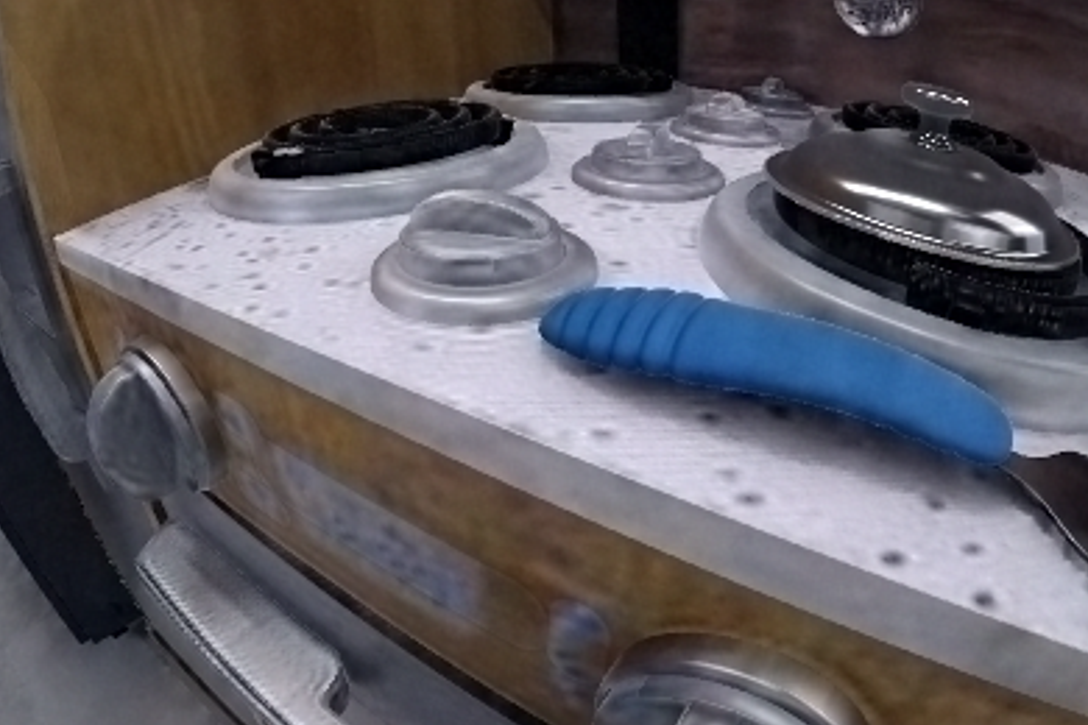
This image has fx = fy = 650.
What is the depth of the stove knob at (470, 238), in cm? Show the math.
Real size ≈ 3.7 cm
Edges: (398, 238), (563, 238)
Size in pixels = 563 - 398 = 165 px
Depth = focal length * real size / size in pixels = 650 * 3.7 / 165 = 14.6 cm
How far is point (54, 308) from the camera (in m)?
0.287
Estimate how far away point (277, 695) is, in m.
0.196
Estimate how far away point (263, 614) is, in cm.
22.6
